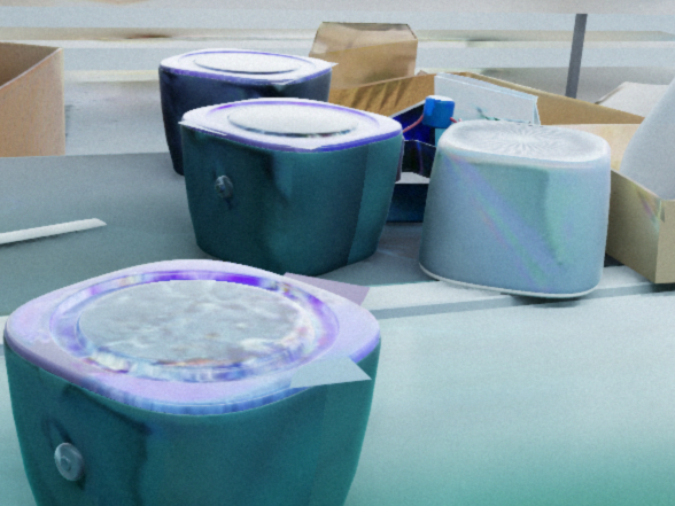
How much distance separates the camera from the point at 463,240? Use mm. 815 millimeters
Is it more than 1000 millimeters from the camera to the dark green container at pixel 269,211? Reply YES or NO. NO
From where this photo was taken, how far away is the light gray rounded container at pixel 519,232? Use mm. 802 millimeters
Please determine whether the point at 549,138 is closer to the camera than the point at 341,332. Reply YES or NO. NO
